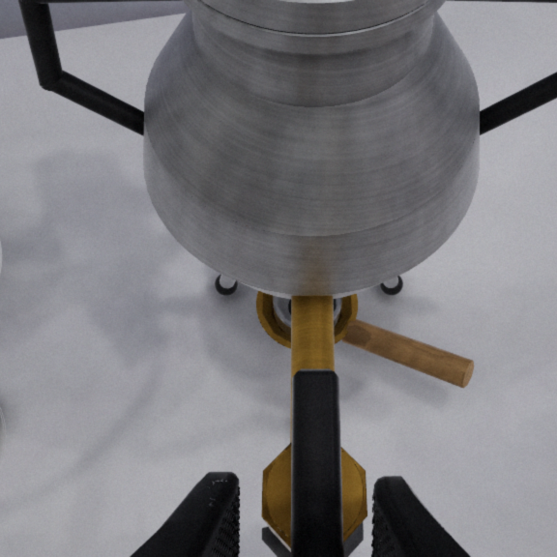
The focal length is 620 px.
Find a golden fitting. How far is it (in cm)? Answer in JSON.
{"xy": [304, 505], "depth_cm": 11.8}
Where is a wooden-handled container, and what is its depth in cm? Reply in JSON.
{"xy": [408, 357], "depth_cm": 30.2}
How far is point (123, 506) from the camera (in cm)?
32.0
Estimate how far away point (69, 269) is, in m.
0.381
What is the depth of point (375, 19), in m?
0.123
